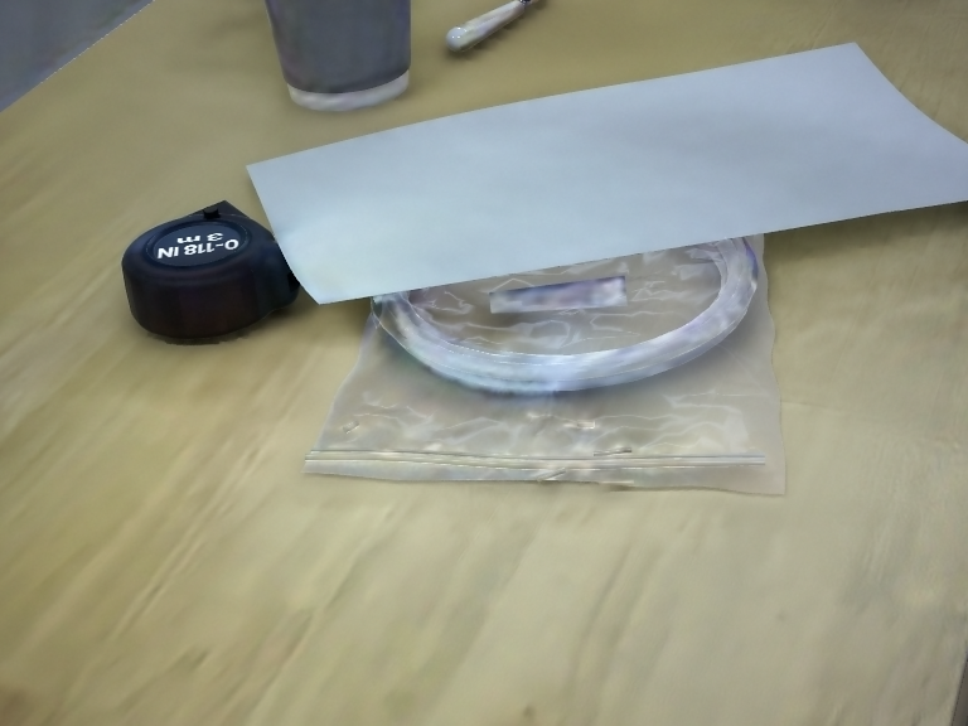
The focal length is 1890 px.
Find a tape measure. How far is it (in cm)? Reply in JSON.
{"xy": [245, 264], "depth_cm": 71.2}
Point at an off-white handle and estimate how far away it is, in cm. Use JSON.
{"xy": [487, 24], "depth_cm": 96.0}
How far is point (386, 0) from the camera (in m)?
0.878
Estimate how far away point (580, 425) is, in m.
0.637
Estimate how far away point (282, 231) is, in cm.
73.6
